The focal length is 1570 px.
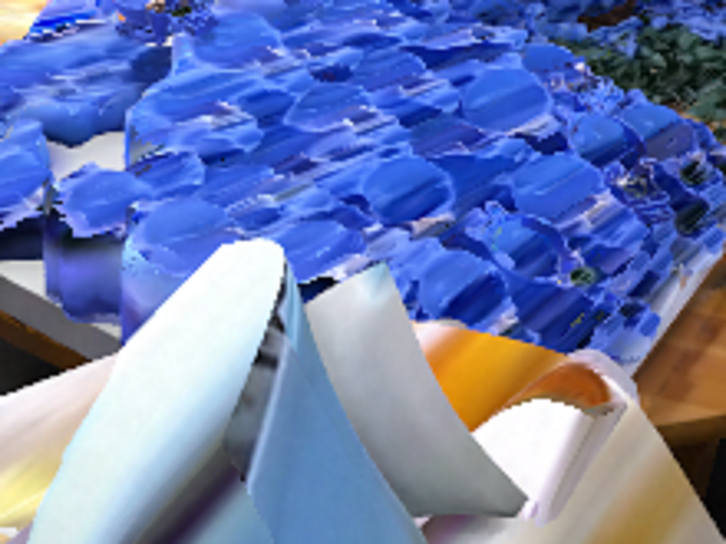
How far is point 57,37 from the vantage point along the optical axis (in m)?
1.268

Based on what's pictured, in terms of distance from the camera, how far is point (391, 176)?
43.24 inches

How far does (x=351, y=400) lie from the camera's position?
2.343 ft

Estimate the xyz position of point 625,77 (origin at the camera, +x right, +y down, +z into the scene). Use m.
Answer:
(0.217, -0.165, 1.364)

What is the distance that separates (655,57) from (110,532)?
887mm

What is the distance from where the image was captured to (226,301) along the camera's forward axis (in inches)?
27.49

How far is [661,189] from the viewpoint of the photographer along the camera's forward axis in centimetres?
116.3

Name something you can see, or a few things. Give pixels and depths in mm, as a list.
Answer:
- tray (11, 295): 1119 mm

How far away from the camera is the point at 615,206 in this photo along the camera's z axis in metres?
1.095

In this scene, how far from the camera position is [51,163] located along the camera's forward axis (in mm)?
1216

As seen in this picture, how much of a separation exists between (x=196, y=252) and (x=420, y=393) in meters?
0.328

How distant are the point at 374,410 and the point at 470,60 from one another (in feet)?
1.687

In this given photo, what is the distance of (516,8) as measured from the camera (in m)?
1.382

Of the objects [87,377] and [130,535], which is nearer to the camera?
[130,535]

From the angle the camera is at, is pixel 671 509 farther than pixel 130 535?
Yes

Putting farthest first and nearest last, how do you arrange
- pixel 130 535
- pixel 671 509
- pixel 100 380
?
pixel 100 380
pixel 671 509
pixel 130 535

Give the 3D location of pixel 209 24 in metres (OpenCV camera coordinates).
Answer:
(-0.114, -0.186, 1.168)

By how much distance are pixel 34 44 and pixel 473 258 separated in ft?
1.480
